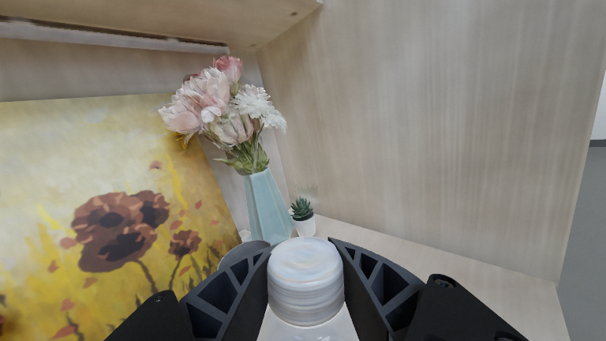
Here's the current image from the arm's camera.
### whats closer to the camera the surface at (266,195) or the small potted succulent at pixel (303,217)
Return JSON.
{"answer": "surface at (266,195)"}

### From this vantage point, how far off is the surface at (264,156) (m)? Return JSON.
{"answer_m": 0.412}

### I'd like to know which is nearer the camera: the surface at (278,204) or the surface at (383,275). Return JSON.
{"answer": "surface at (383,275)"}

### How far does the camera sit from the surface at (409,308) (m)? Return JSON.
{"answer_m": 0.061}

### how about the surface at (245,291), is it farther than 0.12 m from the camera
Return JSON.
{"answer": false}

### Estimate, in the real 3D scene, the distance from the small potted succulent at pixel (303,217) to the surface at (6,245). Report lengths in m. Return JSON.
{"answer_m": 0.443}

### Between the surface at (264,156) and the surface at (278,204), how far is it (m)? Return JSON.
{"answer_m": 0.115}

